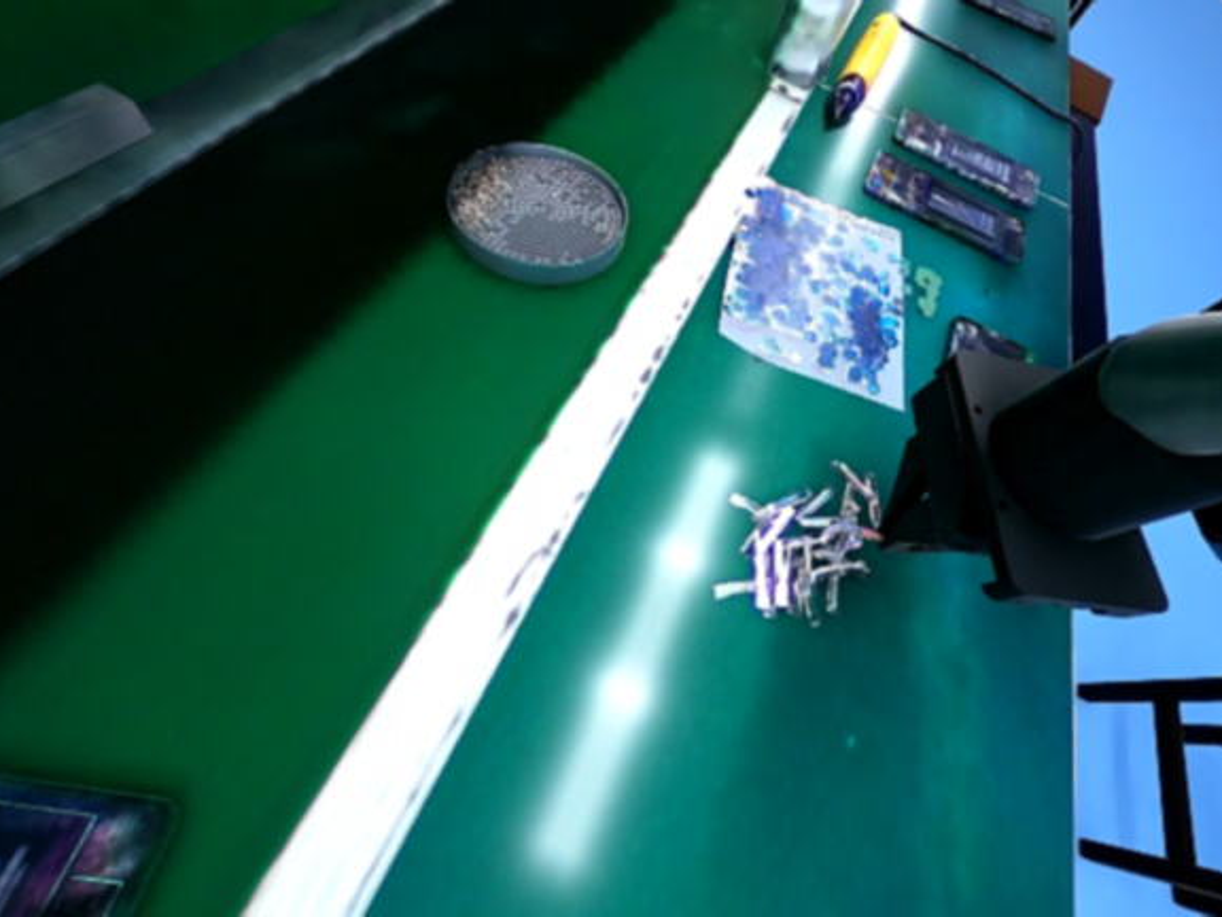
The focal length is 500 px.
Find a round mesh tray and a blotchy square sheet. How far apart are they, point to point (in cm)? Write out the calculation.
Round mesh tray: pixel (520, 185), depth: about 35.3 cm
Blotchy square sheet: pixel (834, 291), depth: about 39.0 cm
Gap across the image: about 24.3 cm
Depth gap = 39.0 - 35.3 = 3.7 cm
Distance = sqrt(gap across the image^2 + depth gap^2) = sqrt(24.3^2 + 3.7^2) = 24.6 cm
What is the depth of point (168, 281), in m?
0.275
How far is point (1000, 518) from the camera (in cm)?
17.4
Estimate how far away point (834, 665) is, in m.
0.265
